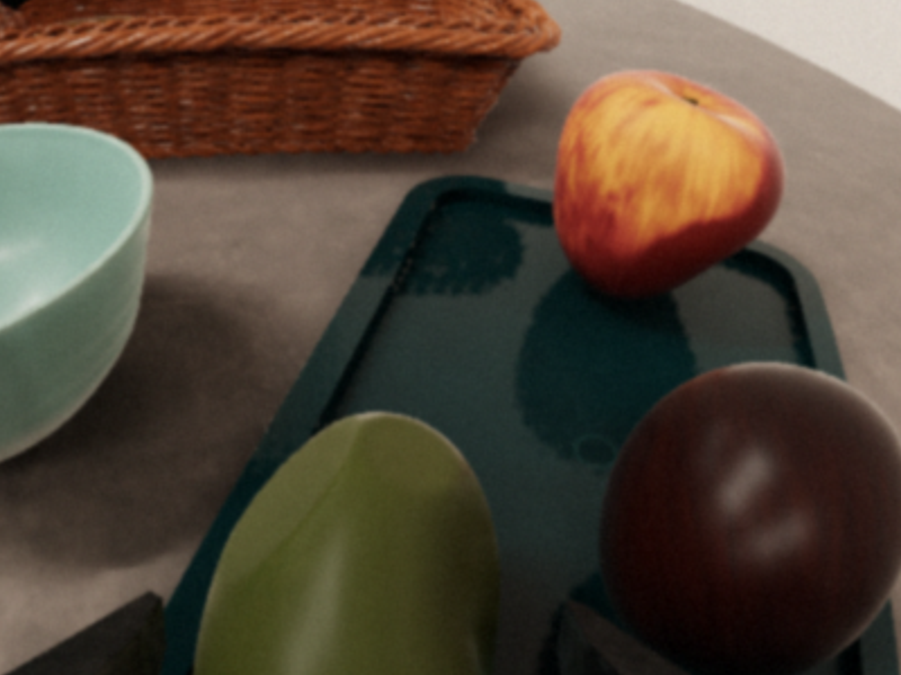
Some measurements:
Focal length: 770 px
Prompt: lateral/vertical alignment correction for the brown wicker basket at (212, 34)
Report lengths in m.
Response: left 0.057 / up 0.124

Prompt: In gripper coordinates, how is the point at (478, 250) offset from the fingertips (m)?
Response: right 0.041 / up 0.042 / forward 0.166

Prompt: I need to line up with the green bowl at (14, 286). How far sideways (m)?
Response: left 0.111

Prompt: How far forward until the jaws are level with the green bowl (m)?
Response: 0.120

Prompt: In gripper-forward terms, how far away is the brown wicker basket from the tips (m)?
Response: 0.188

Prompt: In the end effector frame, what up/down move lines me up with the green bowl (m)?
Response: up 0.039

